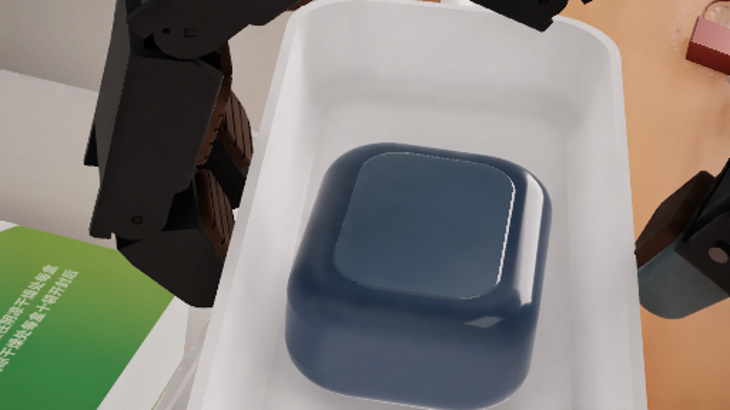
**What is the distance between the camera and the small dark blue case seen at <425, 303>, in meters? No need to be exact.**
I'd say 0.32 m.

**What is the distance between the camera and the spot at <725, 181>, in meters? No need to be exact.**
Around 0.32 m.

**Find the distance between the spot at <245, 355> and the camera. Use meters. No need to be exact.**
Maybe 0.33 m.

